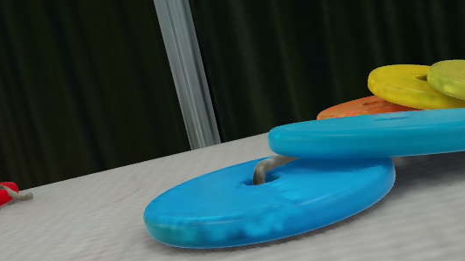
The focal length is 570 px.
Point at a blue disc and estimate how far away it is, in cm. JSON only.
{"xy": [336, 193], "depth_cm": 20.2}
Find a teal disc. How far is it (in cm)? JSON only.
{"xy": [300, 140], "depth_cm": 24.2}
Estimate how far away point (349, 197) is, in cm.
20.3
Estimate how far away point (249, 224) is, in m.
0.20
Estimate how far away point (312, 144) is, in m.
0.24
